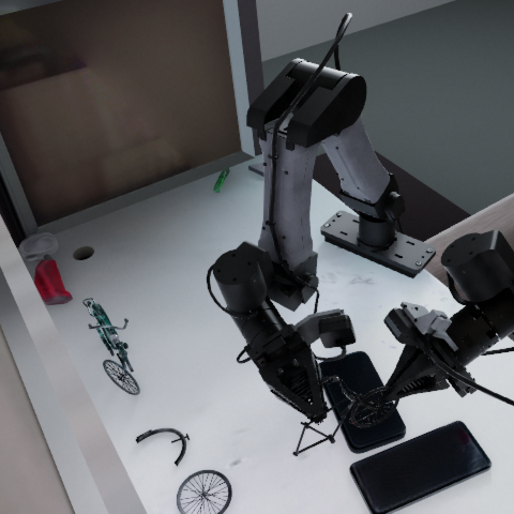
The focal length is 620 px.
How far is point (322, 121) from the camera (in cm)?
71.5
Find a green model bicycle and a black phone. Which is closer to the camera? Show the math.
Green model bicycle: pixel (106, 323), depth: about 88.0 cm
Black phone: pixel (440, 470), depth: about 76.6 cm
Depths: 76.6 < 88.0
Closer to the camera: black phone
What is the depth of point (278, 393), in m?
0.746
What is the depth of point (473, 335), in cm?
73.0
